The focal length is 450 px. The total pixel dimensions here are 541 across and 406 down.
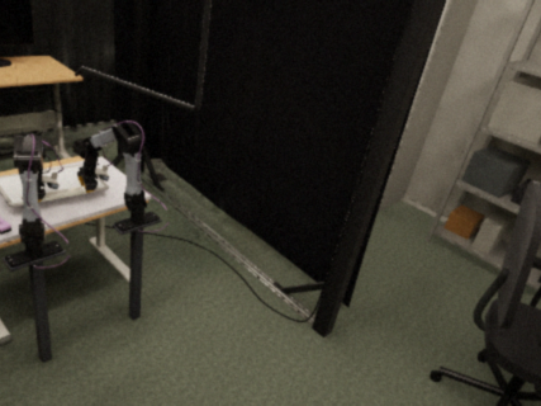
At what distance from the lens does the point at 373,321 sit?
104.05 inches

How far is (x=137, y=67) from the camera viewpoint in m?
3.185

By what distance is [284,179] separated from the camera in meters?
2.621

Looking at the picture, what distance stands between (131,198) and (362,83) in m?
1.168

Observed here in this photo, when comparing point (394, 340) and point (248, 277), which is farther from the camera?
point (248, 277)

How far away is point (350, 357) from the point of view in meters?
2.376

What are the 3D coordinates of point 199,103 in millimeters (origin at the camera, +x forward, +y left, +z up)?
(1112, 176, 247)

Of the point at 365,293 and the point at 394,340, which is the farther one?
the point at 365,293

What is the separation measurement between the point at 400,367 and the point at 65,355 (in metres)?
1.673

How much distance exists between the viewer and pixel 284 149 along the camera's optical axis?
2.546 meters

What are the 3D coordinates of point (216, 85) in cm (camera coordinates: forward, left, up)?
(283.0, 34.5, 74.0)

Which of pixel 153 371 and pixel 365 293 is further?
pixel 365 293

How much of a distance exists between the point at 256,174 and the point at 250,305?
80.7 cm

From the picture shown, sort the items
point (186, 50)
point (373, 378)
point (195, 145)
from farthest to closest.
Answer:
point (195, 145)
point (186, 50)
point (373, 378)

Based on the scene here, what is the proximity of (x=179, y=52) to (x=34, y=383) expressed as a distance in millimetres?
2185

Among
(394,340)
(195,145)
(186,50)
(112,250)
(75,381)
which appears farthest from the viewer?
(195,145)

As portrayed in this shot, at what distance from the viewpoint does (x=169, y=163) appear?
11.770ft

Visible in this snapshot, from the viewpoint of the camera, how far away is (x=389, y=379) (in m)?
2.295

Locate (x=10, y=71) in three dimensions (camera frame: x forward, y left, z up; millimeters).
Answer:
(3005, 1779, 899)

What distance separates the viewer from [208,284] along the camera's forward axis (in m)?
2.653

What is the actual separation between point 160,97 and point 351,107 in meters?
1.184

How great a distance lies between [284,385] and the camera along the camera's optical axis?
2147mm

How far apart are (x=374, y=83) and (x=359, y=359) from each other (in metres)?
1.393
